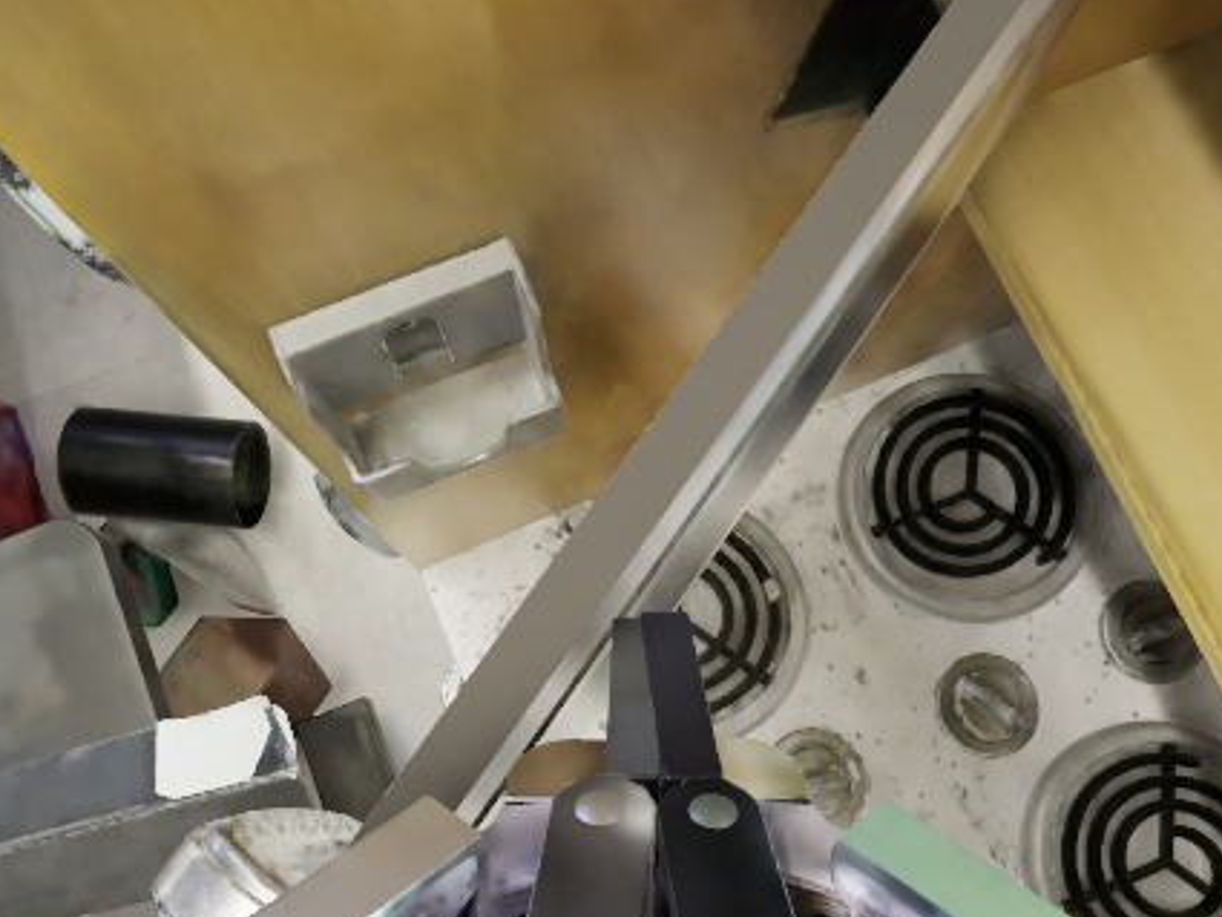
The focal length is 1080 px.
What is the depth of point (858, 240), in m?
0.158
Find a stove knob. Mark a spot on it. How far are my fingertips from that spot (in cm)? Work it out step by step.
Where the fingertips would meet: pixel (646, 677), depth ≈ 16.1 cm
Stove knob: pixel (1002, 708), depth ≈ 52.8 cm
Forward = object depth - fingertip depth = 52.8 - 16.1 = 36.7 cm
Right of the fingertips ≈ 18.3 cm
Down from the fingertips ≈ 5.2 cm
Straight-line distance = √(forward² + right² + down²) = √(36.7² + 18.3² + 5.2²) = 41.3 cm
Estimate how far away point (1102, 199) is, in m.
0.337
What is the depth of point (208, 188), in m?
0.225
